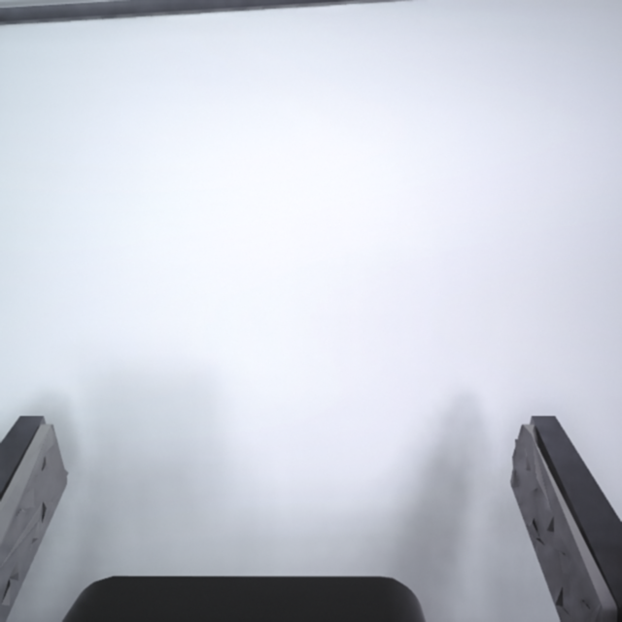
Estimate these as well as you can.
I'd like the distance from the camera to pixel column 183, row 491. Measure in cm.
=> 15 centimeters from the camera.
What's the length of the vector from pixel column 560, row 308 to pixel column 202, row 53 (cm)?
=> 11 centimeters
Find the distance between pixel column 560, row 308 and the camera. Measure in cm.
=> About 15 centimeters.
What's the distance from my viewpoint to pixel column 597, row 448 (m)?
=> Somewhere near 0.15 meters.
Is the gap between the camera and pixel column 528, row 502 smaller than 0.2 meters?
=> yes
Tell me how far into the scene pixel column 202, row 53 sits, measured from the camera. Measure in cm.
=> Roughly 17 centimeters.
